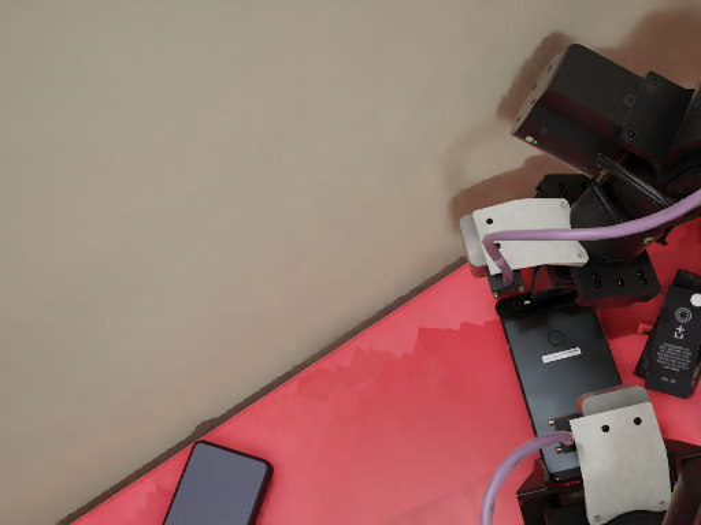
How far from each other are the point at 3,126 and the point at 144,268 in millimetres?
151

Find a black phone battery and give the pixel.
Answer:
(686, 334)

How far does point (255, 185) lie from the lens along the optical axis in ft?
1.568

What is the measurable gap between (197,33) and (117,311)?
20.8cm

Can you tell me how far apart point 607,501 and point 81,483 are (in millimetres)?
426

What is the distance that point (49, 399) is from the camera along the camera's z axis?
0.542m

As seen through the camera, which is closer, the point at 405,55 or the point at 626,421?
the point at 405,55

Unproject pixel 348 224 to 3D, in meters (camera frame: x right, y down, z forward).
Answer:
(-0.001, -0.027, 0.571)

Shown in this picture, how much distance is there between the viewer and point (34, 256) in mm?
425

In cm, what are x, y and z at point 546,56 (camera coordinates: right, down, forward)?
(13.3, -14.0, 53.8)

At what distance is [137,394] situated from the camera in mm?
600

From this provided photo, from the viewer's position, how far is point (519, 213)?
559 mm

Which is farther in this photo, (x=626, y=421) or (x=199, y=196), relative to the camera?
(x=626, y=421)

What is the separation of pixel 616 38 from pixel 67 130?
1.284 feet

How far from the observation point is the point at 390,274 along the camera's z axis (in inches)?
26.38

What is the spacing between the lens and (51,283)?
1.473 ft

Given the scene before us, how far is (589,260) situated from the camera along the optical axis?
0.554 meters

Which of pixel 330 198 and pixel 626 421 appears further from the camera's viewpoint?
pixel 330 198
